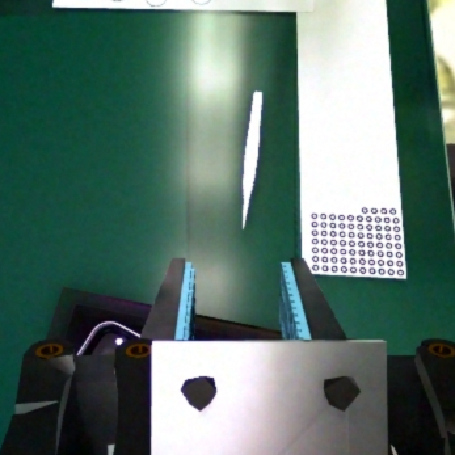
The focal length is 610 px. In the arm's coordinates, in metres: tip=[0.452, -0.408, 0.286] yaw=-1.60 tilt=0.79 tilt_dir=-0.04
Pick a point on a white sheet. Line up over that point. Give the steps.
White sheet: at (338, 26)
Going straight down, the gripper lands at: (227, 398)
Offset right in the image ~ 0.095 m
Offset up in the image ~ 0.313 m
Image right, in the arm's axes = (cos(yaw), sin(yaw)) = (cos(-1.60), sin(-1.60)) = (-0.029, -1.000)
Image up, in the arm's axes = (-sin(yaw), cos(yaw)) = (1.000, -0.029)
Move = offset right * image right + offset up * image up = 0.095 * (-0.029, -1.000) + 0.313 * (1.000, -0.029) = (0.310, -0.104) m
Goal = tip + move = (0.452, -0.408) + (0.310, -0.104) = (0.762, -0.512) m
Length of the move = sqrt(0.310**2 + (-0.104)**2) = 0.327 m
Lined up before the move (within 0.02 m)? 0.327 >= 0.02, so no
